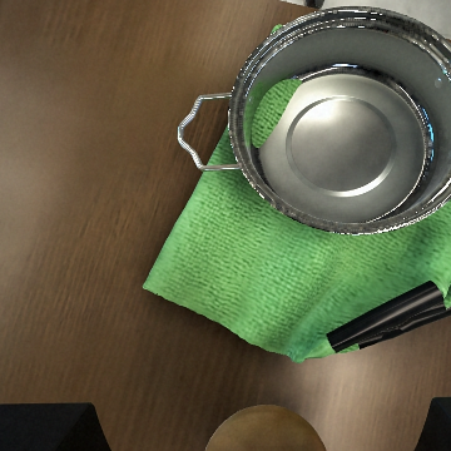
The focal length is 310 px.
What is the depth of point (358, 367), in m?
0.156
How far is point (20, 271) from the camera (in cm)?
15.8
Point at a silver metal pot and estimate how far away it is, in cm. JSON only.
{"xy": [357, 149], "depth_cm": 15.0}
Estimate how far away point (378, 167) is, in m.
0.147
